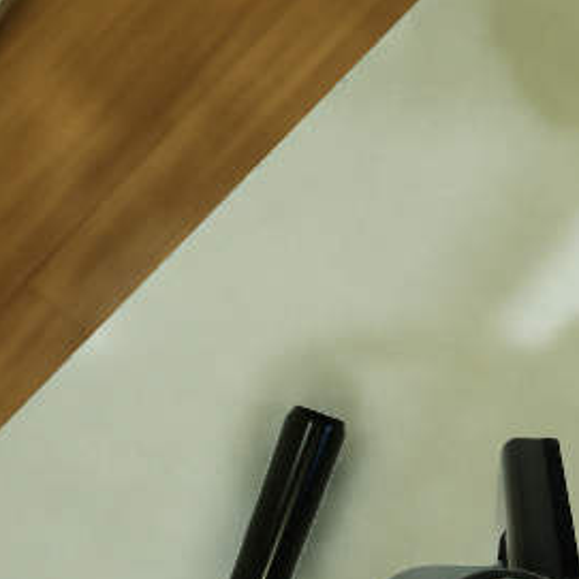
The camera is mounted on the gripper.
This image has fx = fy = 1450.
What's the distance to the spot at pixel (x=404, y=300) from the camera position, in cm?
Around 25.5 centimetres.
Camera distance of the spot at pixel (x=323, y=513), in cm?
Around 25.0 centimetres.
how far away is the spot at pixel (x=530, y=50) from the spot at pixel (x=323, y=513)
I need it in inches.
It comes to 3.6 inches.
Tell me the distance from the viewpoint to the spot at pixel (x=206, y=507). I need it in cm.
Looks like 25.3 centimetres.
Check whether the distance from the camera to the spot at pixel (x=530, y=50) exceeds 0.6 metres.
Nope
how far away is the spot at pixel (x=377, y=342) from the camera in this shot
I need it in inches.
10.0 inches from the camera.
